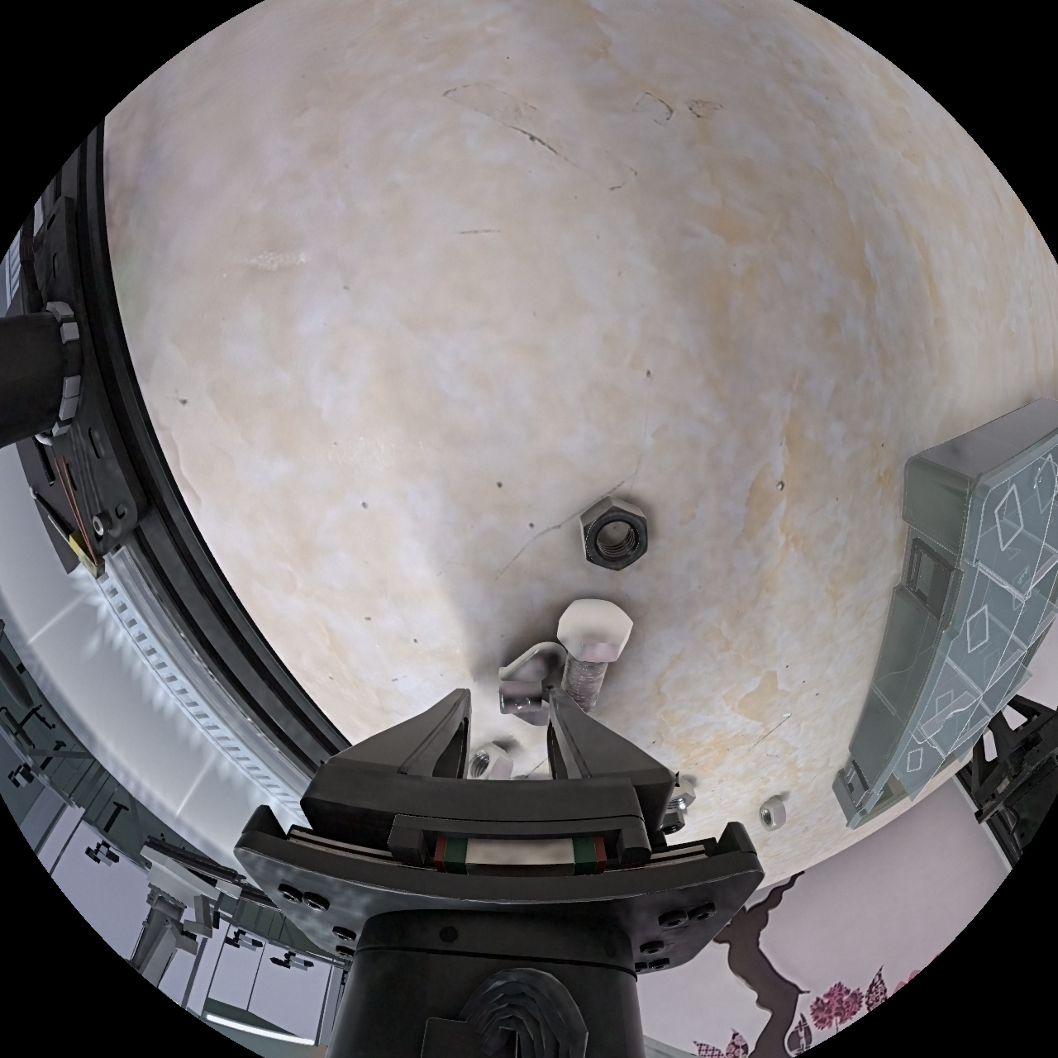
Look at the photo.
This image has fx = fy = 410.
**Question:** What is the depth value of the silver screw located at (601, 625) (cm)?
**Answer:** 13.5

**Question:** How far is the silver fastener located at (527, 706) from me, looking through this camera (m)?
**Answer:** 0.147

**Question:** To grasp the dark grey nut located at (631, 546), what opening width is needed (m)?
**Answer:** 0.021

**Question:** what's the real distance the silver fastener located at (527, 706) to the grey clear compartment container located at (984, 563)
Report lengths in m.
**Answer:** 0.250

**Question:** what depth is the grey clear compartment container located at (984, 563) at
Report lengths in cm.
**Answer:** 11.7

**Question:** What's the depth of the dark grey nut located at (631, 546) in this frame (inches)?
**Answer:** 5.2

